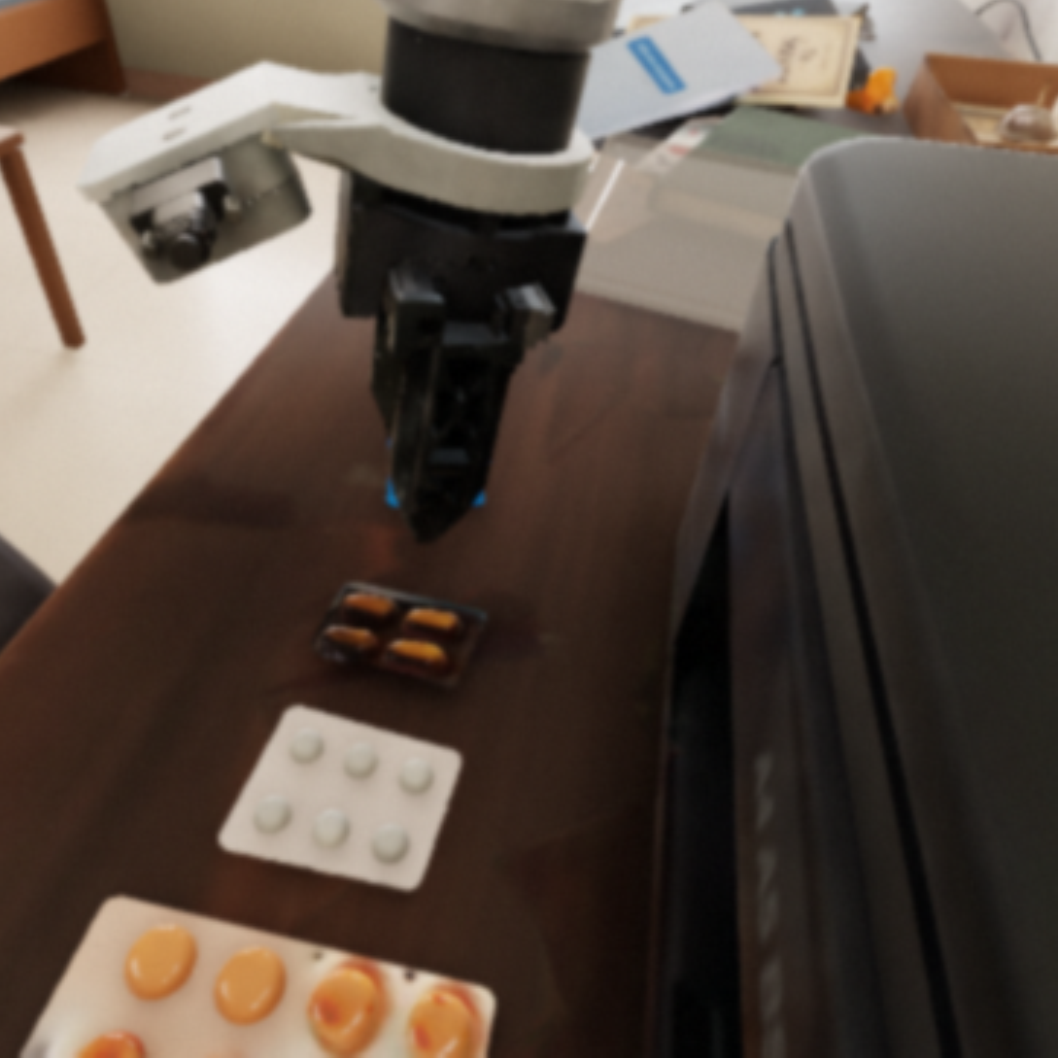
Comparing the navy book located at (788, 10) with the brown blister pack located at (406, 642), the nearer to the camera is the brown blister pack.
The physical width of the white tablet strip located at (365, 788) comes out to 5.9 centimetres.
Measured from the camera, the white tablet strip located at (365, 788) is 23.8 centimetres away.
